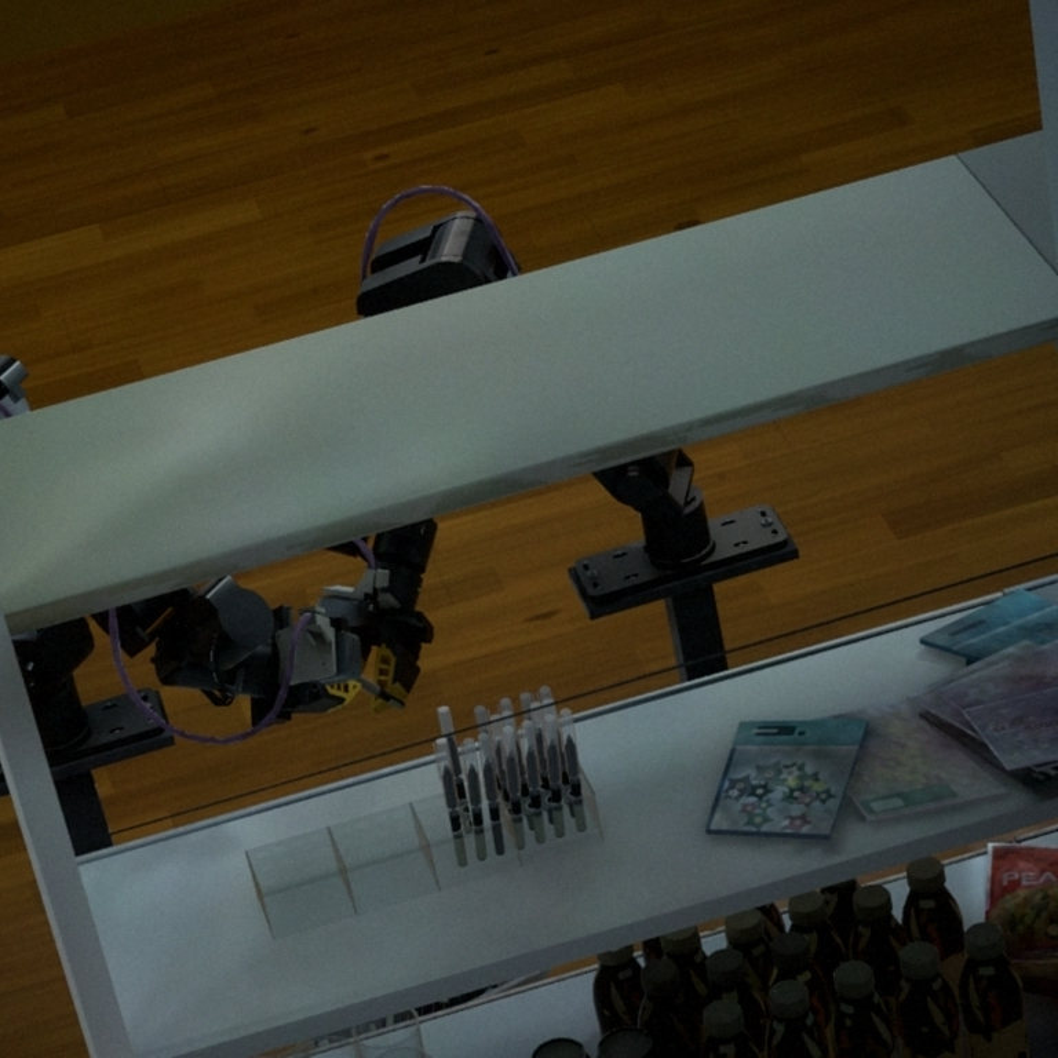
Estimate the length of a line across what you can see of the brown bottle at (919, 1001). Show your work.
Actual size ≈ 5.6 cm
Endpoints: (894, 1005), (955, 997)
Apparent size = √((955 − 894)² + (1005 − 997)²) = 62 px
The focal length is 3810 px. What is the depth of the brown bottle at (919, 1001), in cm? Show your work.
Depth = focal length × actual size ÷ apparent size = 3810 × 5.6 ÷ 62 = 344.1 cm
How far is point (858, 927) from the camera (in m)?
3.518
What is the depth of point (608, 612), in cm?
362.1
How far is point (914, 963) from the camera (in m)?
3.417
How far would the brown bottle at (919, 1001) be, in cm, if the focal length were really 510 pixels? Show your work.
Depth = focal length × actual size ÷ apparent size = 510 × 5.6 ÷ 62 = 46.1 cm
